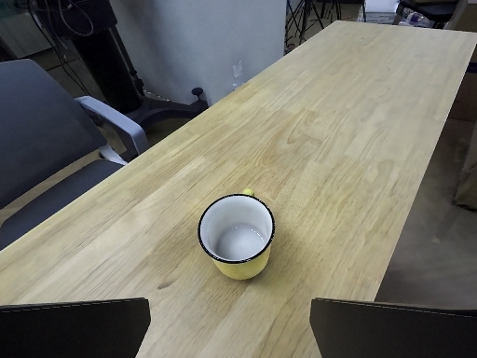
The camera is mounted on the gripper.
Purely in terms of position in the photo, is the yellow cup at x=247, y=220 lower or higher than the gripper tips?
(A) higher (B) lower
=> A
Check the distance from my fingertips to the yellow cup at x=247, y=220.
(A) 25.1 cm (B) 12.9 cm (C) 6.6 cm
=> A
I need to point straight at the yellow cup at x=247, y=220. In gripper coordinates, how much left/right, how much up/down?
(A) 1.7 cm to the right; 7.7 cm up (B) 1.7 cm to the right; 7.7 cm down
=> B
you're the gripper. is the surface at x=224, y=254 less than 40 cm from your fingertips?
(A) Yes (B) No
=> A
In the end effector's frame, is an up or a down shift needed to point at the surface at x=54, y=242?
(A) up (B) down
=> B
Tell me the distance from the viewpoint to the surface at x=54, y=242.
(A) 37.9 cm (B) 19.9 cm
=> A
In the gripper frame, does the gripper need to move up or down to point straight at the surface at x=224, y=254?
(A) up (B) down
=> B
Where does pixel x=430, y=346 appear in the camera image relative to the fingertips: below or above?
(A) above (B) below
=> B
